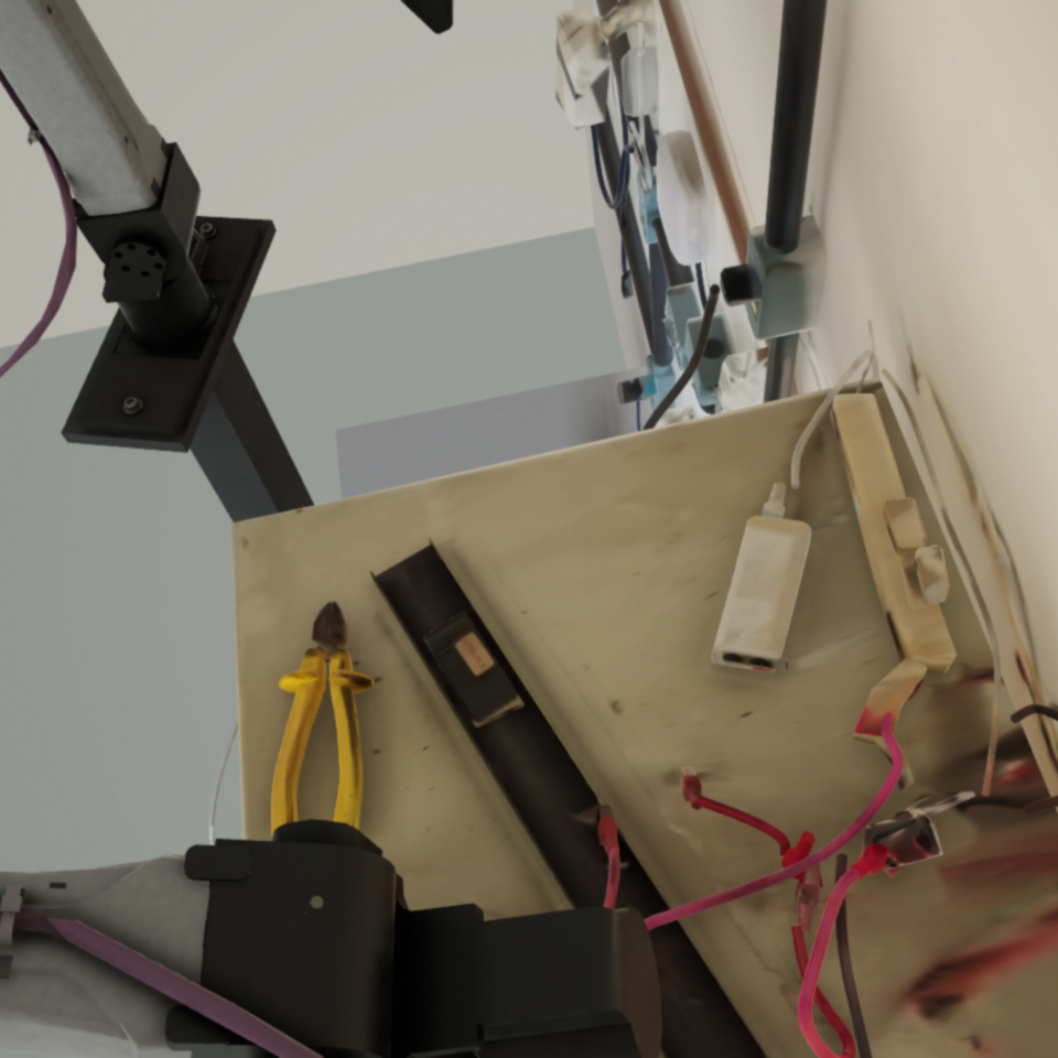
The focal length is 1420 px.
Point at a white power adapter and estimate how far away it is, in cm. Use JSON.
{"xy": [747, 632], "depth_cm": 87.0}
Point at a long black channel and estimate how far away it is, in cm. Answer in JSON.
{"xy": [568, 814], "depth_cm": 85.0}
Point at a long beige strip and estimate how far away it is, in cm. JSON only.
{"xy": [887, 508], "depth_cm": 89.2}
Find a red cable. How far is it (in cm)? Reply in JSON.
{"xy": [794, 866], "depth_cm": 76.9}
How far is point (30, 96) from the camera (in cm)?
88.3
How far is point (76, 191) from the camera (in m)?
0.94
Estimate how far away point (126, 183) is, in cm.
93.7
